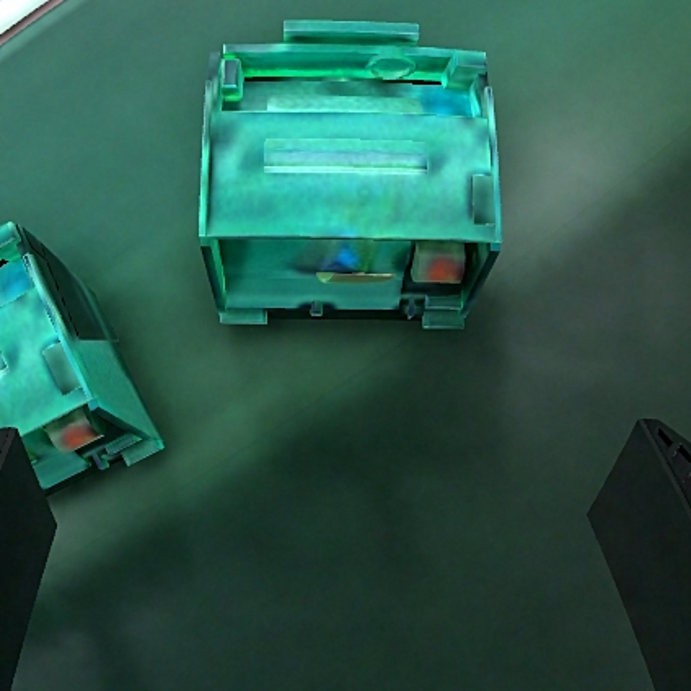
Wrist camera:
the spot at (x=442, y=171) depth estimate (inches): 5.6
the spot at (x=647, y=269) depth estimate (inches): 7.6
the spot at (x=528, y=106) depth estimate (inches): 7.5
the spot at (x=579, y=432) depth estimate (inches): 7.5
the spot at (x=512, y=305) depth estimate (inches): 7.5
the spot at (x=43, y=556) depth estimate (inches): 3.7
